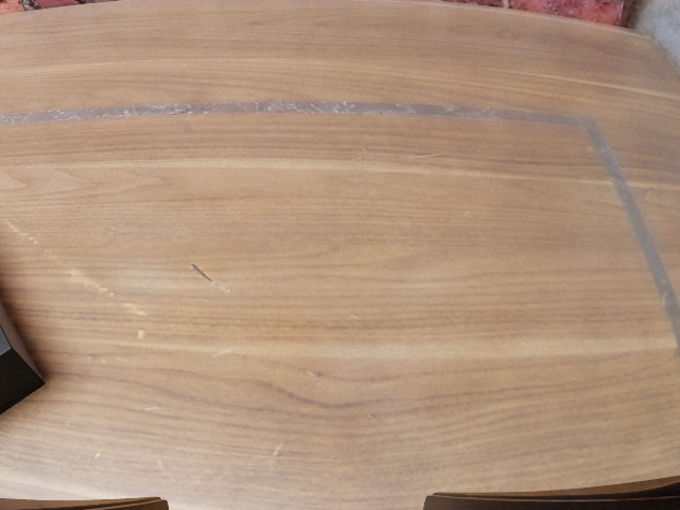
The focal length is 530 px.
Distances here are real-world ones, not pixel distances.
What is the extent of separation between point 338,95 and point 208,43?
0.18 m

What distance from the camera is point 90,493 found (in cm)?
27.3

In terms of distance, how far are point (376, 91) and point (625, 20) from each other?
21.88 inches

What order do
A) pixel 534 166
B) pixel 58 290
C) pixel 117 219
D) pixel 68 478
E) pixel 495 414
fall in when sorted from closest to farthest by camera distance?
pixel 68 478
pixel 495 414
pixel 58 290
pixel 117 219
pixel 534 166

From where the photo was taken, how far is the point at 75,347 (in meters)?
0.33

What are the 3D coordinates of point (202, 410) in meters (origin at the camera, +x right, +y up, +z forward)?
(-0.084, -0.098, 0.315)

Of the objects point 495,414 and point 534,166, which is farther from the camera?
point 534,166

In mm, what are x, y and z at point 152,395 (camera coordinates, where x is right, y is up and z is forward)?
(-119, -91, 317)

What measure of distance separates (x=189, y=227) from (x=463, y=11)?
491 mm

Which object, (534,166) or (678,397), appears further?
(534,166)

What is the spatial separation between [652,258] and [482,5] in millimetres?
439

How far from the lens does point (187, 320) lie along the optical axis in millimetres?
353

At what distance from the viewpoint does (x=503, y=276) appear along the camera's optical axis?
1.294 ft

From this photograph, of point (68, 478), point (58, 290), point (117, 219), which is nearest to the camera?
point (68, 478)

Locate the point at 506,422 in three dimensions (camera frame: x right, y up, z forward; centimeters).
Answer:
(11.0, -10.8, 32.4)

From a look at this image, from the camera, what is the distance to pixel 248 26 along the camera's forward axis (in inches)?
23.40

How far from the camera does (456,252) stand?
40.5 cm

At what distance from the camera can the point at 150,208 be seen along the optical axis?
41.1cm

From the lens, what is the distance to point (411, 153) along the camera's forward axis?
470 millimetres

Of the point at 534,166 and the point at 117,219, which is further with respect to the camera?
the point at 534,166

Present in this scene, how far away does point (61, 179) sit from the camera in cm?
42.4

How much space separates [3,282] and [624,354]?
47.9 cm

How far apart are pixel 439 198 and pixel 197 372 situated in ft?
0.79
